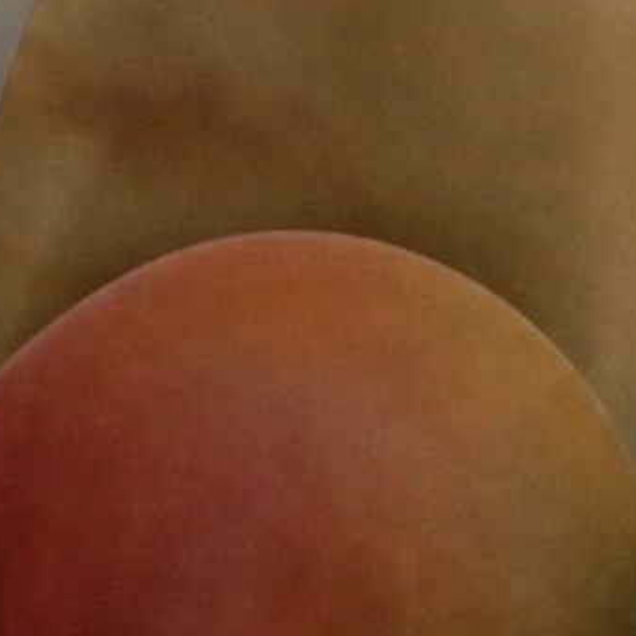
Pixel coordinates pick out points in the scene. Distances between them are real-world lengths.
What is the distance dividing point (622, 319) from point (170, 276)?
6.8 centimetres

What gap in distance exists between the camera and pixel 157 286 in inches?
4.82

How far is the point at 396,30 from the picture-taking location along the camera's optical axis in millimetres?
157

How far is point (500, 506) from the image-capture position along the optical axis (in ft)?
0.357

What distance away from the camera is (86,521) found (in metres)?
0.110

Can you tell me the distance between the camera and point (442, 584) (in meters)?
0.105

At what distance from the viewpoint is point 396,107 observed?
16.0cm

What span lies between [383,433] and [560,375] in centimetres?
2.4

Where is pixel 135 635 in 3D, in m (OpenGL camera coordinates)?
(-0.014, -0.024, -0.105)

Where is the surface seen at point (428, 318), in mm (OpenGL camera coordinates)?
(10, 0, -119)

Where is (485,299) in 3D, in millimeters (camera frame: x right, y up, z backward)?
(16, 2, -128)

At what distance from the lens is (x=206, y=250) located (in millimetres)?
128

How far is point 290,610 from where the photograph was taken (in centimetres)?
10.4

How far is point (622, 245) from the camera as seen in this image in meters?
0.166

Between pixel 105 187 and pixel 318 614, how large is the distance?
0.074 meters
